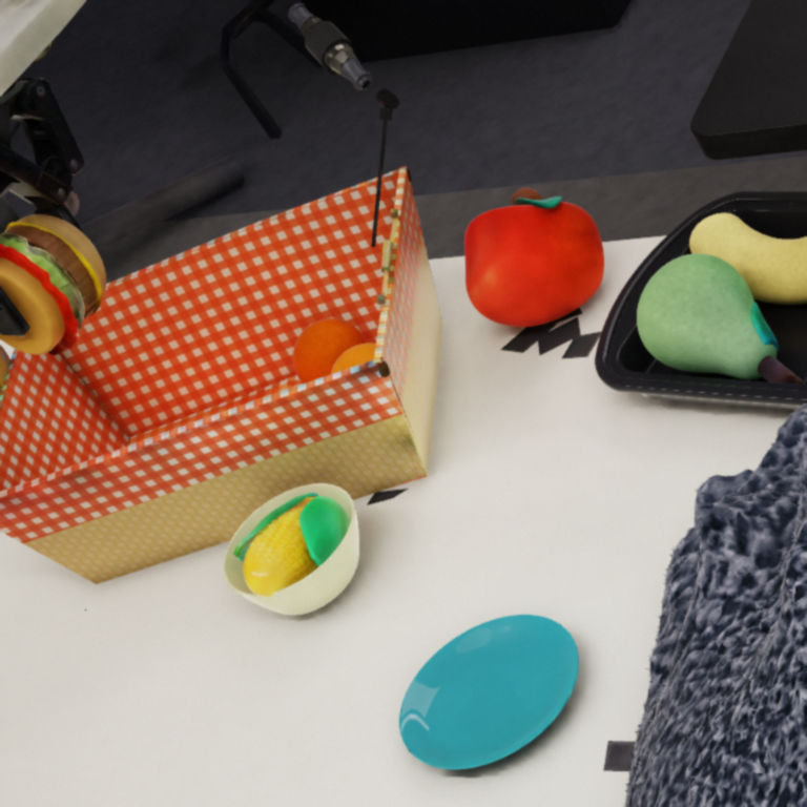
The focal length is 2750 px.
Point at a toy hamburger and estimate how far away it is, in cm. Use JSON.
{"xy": [42, 263], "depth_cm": 151.9}
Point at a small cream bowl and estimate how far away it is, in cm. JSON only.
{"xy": [331, 580], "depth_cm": 146.8}
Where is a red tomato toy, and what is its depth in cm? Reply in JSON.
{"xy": [538, 241], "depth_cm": 154.2}
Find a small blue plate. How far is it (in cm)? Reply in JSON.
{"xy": [458, 685], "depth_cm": 138.4}
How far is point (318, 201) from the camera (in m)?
1.61
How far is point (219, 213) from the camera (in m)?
3.54
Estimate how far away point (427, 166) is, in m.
3.37
